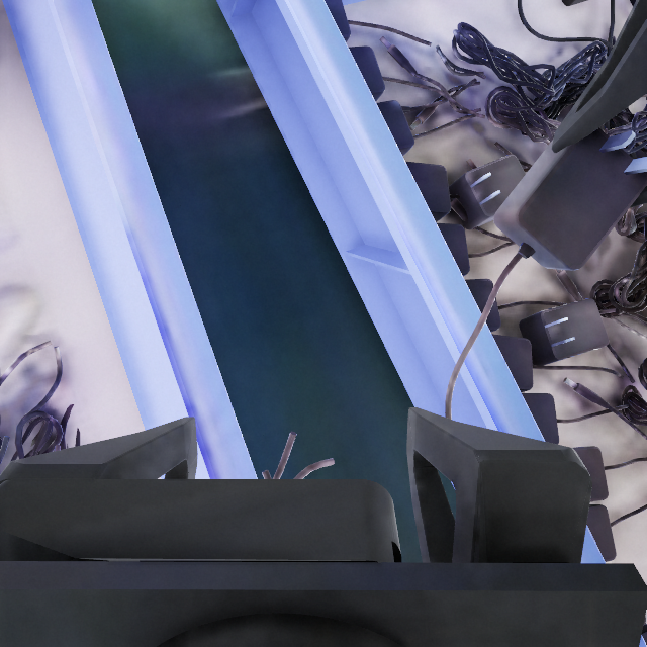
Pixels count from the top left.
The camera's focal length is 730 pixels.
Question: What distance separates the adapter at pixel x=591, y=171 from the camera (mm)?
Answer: Roughly 269 mm.

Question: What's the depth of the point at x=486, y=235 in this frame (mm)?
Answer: Roughly 501 mm.

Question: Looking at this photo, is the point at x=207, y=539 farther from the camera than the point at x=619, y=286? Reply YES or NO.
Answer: NO.

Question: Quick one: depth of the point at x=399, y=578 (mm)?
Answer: Roughly 103 mm.

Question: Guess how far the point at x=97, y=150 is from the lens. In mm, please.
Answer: Roughly 334 mm.

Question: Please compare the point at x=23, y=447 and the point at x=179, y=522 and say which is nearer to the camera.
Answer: The point at x=179, y=522.

